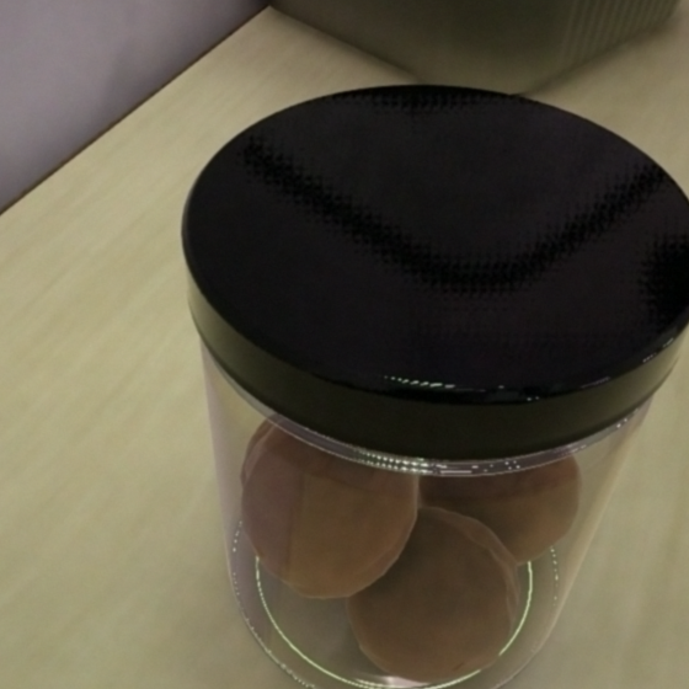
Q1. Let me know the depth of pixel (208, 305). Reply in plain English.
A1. By my estimate, pixel (208, 305) is 0.122 m from the camera.

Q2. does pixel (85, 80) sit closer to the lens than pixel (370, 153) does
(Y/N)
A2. N

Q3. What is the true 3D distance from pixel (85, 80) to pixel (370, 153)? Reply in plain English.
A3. The distance separating pixel (85, 80) and pixel (370, 153) is roughly 0.224 m.

